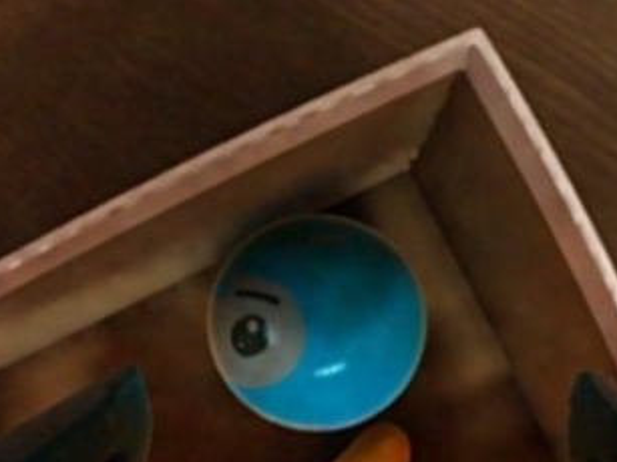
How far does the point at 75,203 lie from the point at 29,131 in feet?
0.112

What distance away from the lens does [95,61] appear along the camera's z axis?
0.204 m

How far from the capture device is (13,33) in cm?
20.6

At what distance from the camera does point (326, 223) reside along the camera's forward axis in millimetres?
150

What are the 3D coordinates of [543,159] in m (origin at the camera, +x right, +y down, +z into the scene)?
(0.039, -0.012, 0.094)

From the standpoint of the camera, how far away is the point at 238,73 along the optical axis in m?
0.202

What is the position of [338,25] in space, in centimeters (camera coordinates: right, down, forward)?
(1.0, -7.3, 20.3)

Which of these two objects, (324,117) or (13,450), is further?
(324,117)

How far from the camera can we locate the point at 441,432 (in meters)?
0.186

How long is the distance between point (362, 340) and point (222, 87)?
0.109 meters

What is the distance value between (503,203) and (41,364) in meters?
0.160

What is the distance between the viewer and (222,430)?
187mm

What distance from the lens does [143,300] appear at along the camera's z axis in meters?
0.192

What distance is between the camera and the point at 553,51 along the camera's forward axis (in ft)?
0.657

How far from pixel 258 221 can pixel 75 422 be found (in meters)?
0.095
